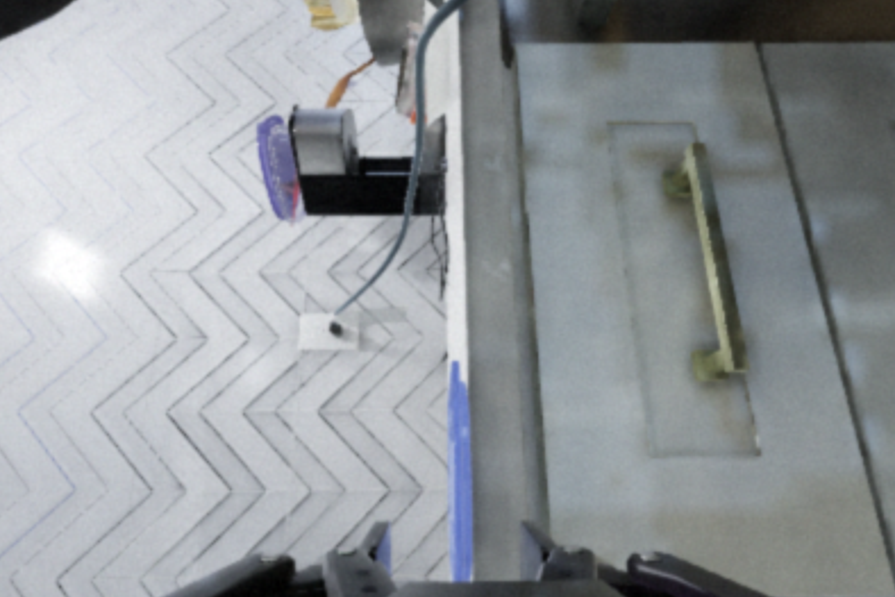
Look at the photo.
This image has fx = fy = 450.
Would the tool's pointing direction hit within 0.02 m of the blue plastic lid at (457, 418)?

no

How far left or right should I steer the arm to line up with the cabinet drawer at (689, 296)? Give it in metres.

Just about 0.158 m right.

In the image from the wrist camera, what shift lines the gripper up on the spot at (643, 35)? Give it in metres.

The offset is 0.154 m right and 0.338 m up.

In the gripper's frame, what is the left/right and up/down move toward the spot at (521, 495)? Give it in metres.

The offset is 0.038 m right and 0.003 m up.

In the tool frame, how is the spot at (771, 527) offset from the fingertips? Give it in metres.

In the gripper's own frame, the offset from the fingertips to the spot at (771, 527) is 0.181 m right, 0.017 m down and 0.092 m forward.

